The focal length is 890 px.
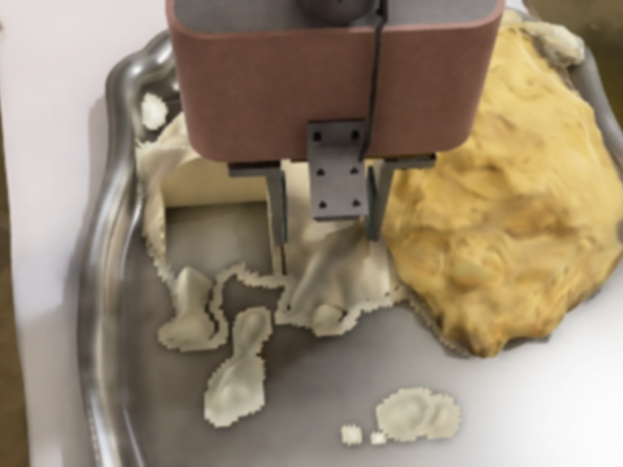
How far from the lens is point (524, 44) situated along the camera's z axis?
606 mm

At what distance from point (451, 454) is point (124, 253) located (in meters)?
0.23

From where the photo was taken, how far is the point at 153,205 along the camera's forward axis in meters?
0.54

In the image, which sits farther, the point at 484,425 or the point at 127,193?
the point at 127,193

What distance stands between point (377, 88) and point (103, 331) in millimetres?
210

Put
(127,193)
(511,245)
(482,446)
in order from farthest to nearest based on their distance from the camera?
(127,193) → (511,245) → (482,446)

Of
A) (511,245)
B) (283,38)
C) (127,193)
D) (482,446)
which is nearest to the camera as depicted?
(283,38)

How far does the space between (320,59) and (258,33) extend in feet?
0.10

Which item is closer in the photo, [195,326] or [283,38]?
[283,38]

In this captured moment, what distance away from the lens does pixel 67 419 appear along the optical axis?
47.9 cm

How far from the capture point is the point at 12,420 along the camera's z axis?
122.7cm

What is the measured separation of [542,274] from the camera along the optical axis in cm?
49.7

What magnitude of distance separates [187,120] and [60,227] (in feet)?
0.56

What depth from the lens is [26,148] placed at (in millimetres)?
594

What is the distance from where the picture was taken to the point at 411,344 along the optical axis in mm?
506

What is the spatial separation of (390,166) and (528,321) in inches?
4.83

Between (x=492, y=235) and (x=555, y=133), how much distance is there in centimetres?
8.3

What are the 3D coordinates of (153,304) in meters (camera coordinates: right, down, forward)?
(-0.093, 0.041, 0.520)

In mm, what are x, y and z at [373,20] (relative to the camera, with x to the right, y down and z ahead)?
(27, -91, 379)

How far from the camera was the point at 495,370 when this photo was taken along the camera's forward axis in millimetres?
497

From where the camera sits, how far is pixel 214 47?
37.5cm

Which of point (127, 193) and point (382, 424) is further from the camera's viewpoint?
point (127, 193)

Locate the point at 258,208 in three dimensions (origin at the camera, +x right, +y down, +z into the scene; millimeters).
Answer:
(-33, -16, 563)
